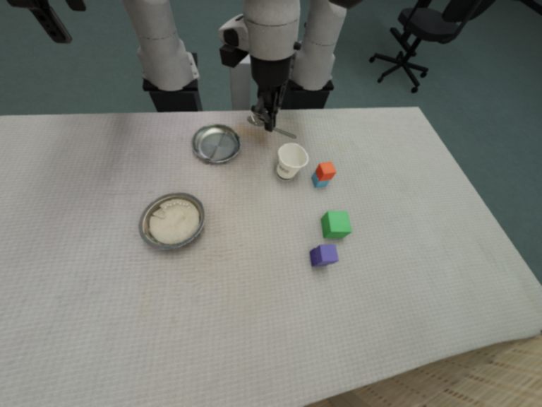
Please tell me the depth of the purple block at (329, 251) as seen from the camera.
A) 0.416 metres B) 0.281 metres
A
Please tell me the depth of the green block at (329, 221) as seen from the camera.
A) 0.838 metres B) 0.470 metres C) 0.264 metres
B
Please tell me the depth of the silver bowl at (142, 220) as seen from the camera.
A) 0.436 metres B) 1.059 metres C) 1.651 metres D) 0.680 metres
A
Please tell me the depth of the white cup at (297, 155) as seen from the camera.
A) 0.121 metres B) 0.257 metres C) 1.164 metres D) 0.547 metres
D
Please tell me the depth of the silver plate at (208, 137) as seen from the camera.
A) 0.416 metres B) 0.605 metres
B
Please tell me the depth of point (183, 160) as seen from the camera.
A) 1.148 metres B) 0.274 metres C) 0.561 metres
C
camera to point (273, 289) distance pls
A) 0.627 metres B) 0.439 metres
B
